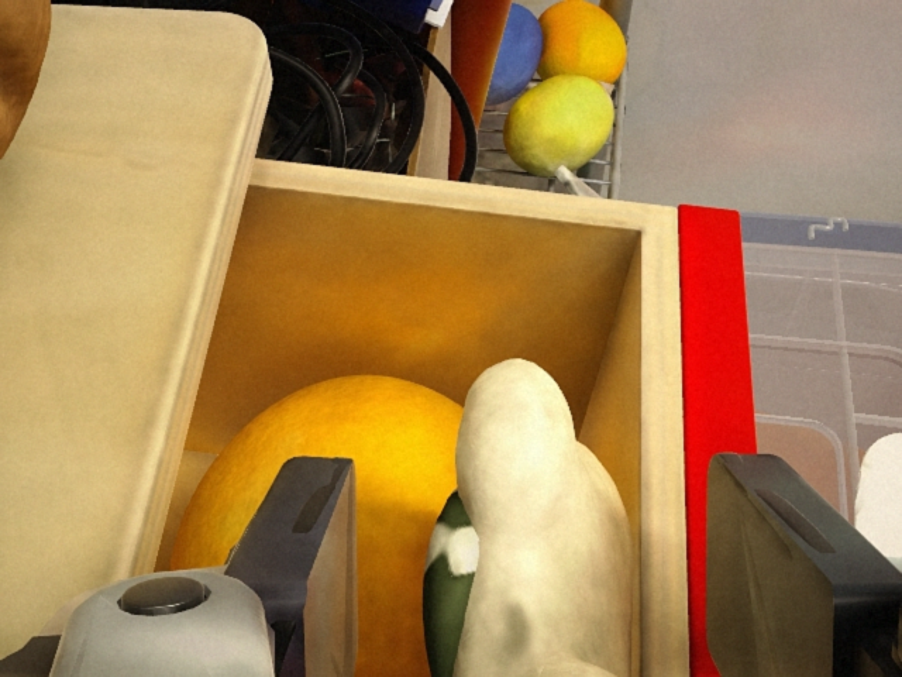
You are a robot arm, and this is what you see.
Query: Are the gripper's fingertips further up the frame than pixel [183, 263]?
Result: No
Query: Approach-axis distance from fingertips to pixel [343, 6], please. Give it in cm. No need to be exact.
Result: 40 centimetres
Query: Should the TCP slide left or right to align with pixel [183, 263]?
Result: Left
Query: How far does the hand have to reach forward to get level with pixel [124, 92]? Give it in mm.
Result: 46 millimetres
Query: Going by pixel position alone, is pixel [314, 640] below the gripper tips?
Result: Yes
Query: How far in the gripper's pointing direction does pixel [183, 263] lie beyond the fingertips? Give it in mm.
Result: 24 millimetres
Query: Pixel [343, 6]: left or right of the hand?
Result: Left
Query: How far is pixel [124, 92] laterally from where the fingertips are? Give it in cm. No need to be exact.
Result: Left 5 centimetres
